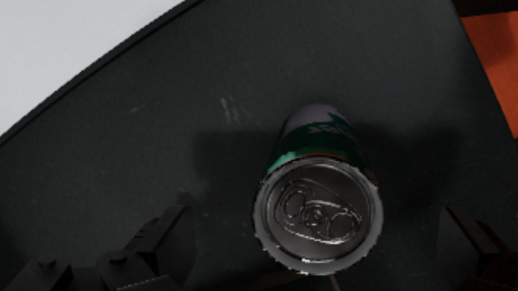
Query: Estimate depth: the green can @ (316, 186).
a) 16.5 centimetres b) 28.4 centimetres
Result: a
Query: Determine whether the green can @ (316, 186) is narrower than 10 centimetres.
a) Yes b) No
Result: a
